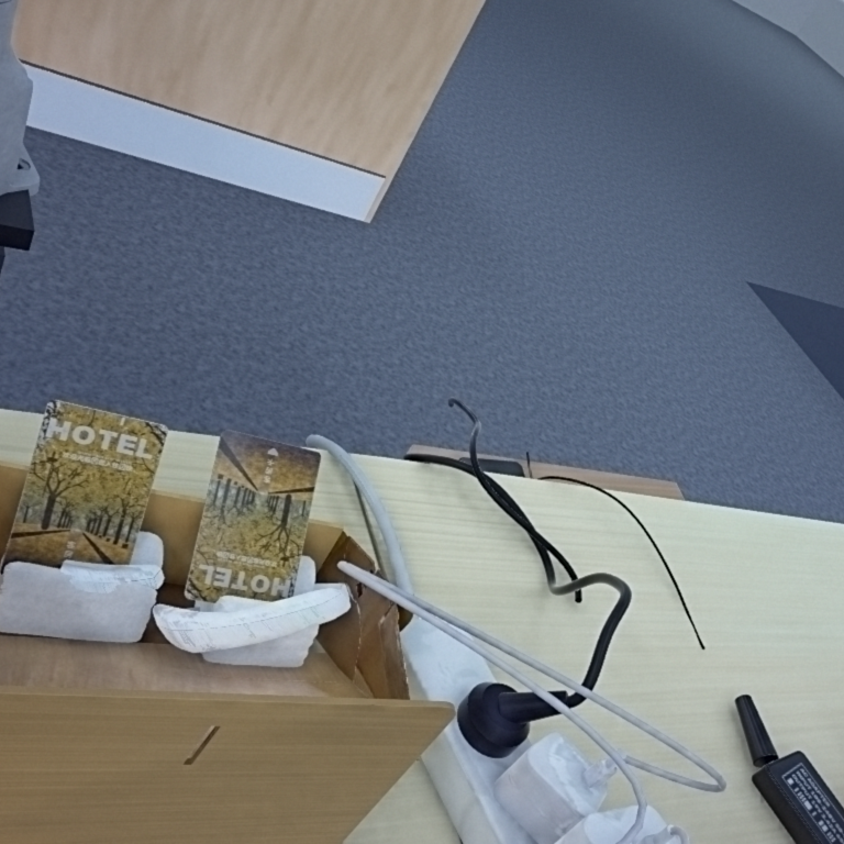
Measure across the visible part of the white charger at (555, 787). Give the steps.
True span ≈ 4.6 cm
Edge pixels: (519, 824), (586, 757)
Span in pixels = √((586 − 519)² + (824 − 757)²) = 95 px
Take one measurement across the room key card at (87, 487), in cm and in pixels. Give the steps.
True span ≈ 7.3 cm
Edge pixels: (67, 560), (109, 412)
Span in pixels = √((109 − 67)² + (560 − 412)²) = 154 px
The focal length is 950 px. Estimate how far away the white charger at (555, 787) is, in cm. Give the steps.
Distance = focal length × true span / span in pixels = 950 × 4.6 / 95 = 46.0 cm
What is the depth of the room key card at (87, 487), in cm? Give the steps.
Distance = focal length × true span / span in pixels = 950 × 7.3 / 154 = 45.0 cm
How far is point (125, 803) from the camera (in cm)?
35.2
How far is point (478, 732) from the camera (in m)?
0.487
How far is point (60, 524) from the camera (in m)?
0.442
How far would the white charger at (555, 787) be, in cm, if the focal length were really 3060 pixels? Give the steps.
Distance = focal length × true span / span in pixels = 3060 × 4.6 / 95 = 148.2 cm
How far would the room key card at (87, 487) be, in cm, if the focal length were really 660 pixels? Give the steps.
Distance = focal length × true span / span in pixels = 660 × 7.3 / 154 = 31.3 cm
